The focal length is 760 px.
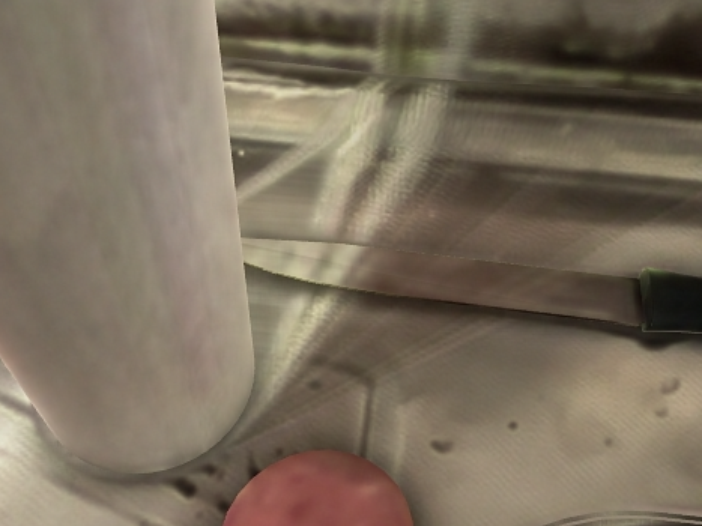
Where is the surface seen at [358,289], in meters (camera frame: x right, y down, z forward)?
(0.002, 0.008, 0.237)

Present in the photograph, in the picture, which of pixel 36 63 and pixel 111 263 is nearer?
pixel 36 63

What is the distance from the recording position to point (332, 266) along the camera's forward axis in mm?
241

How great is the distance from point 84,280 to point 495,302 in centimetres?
14.0

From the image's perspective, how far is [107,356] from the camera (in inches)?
6.01

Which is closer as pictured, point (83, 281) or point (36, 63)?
point (36, 63)

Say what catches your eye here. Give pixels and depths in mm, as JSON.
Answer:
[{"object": "black handled knife", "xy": [385, 271], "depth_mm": 241}]

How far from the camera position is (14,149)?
103 mm

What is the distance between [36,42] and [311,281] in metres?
0.15

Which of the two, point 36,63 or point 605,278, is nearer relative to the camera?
point 36,63

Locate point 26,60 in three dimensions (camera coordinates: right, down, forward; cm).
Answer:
(-4.0, -2.5, 9.3)

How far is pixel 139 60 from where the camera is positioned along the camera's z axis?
4.11 inches

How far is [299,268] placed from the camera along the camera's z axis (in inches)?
9.46

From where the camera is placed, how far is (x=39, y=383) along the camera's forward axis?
0.542ft

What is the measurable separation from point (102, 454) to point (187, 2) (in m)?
0.13

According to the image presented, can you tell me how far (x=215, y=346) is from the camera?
0.578 feet

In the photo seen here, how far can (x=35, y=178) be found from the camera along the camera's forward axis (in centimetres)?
10.9
